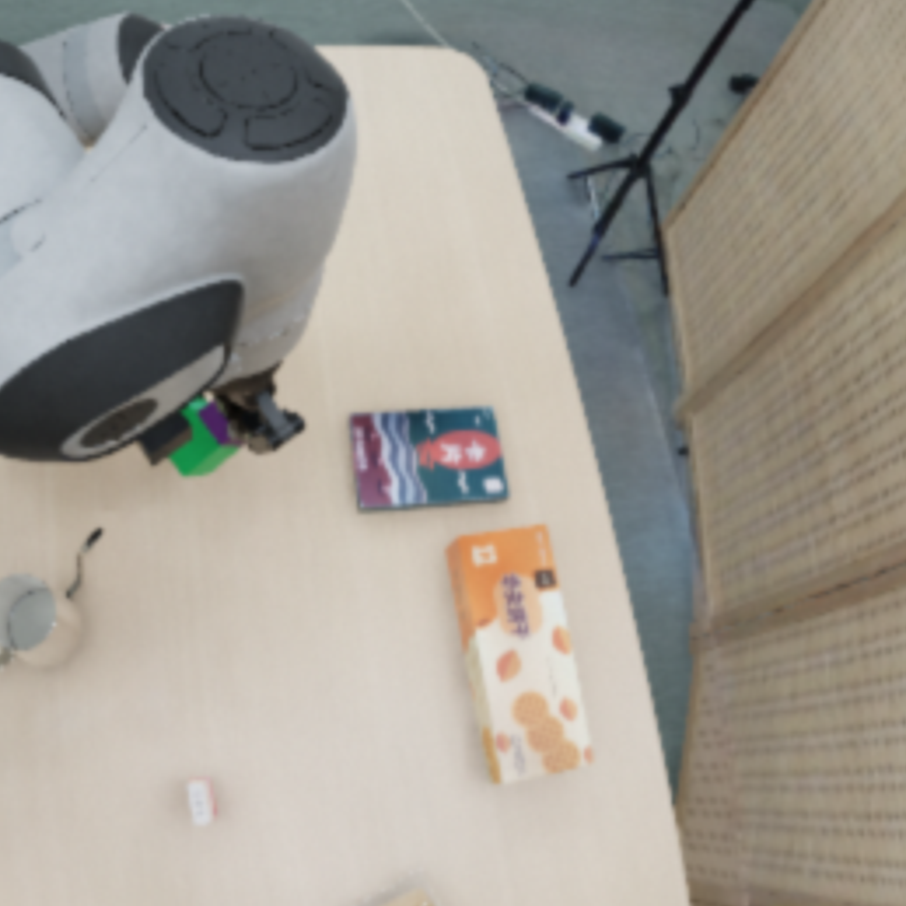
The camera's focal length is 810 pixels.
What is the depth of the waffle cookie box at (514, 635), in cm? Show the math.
Real span: about 22.2 cm
Opposite edges: (495, 531), (541, 775)
Apparent span = sqrt((541 - 495)^2 + (775 - 531)^2) = 248 px
Depth = focal length * real span / apparent span = 810 * 22.2 / 248 = 72.5 cm
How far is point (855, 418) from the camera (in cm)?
112.0
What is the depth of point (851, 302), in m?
1.140
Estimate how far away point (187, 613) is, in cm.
70.0
